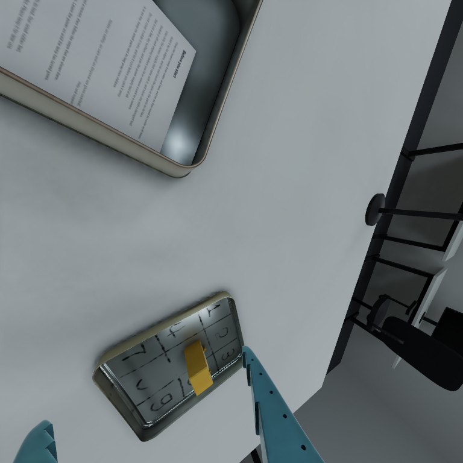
Question: Where is the yellow block at 202,381 left-right relative to the gripper fingers, and how far?
Answer: 2.9 cm left

Question: Where is the deep metal bin at 216,68 left-right relative to the gripper fingers, and how far?
Answer: 0.7 cm left

Question: Where is the spot at pixel 249,108 left-right relative to the gripper fingers, and how far?
Answer: 2.9 cm right

Question: Where is the silver metal tray lid at 137,377 left-right relative to the gripper fingers, and how far?
Answer: 11.5 cm left

